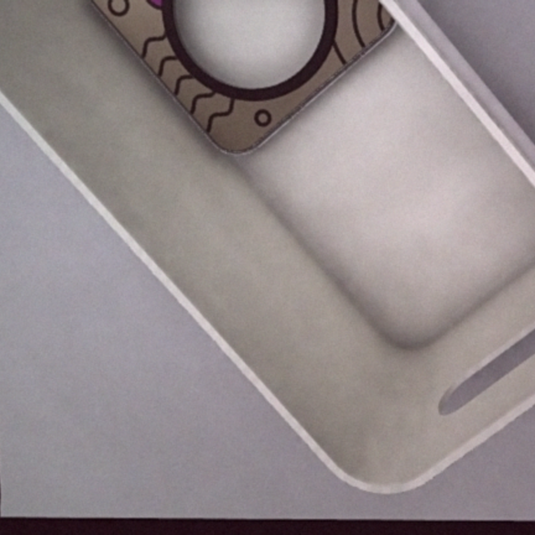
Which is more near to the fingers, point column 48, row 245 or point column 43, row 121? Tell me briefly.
Point column 43, row 121.
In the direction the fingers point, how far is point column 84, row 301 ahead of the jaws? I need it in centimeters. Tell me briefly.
Close to 23.7 centimeters.
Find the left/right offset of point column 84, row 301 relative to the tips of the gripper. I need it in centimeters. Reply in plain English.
11.3 centimeters to the left to line up with point column 84, row 301.
